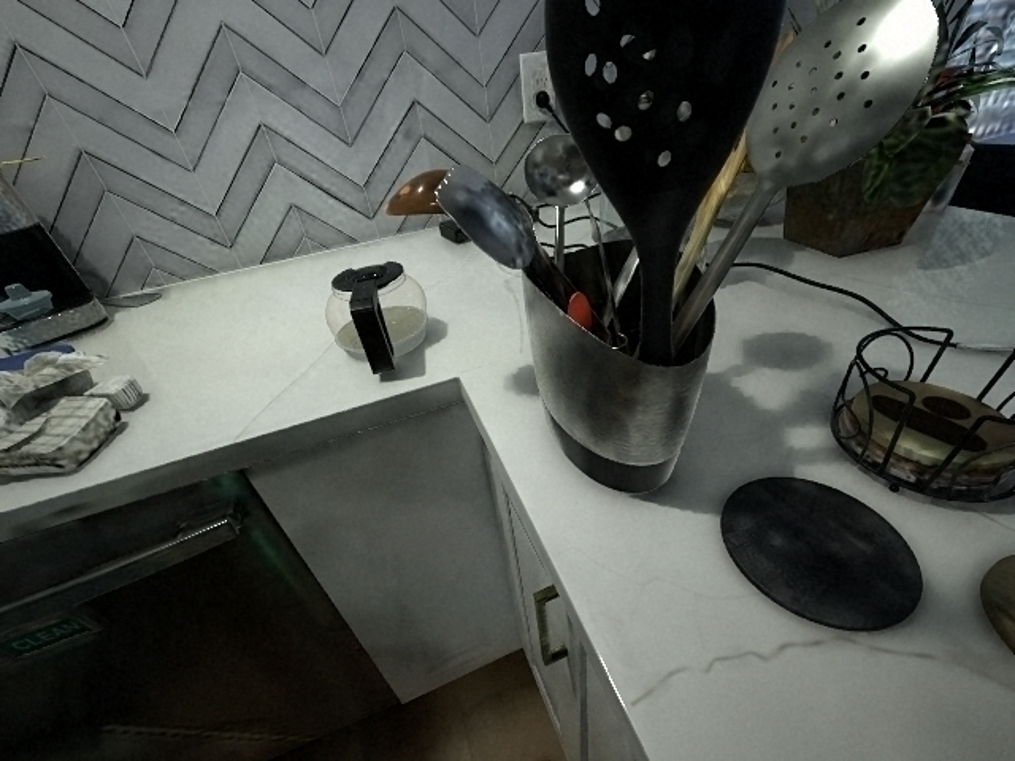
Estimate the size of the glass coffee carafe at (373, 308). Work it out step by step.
Real span: about 13.0 cm
Opposite edges: (339, 274), (413, 348)
Apparent span = sqrt((413 - 339)^2 + (348 - 274)^2) = 105 px
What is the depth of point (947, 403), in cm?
33.8
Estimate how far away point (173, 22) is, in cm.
71.5
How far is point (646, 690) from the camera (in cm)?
23.6
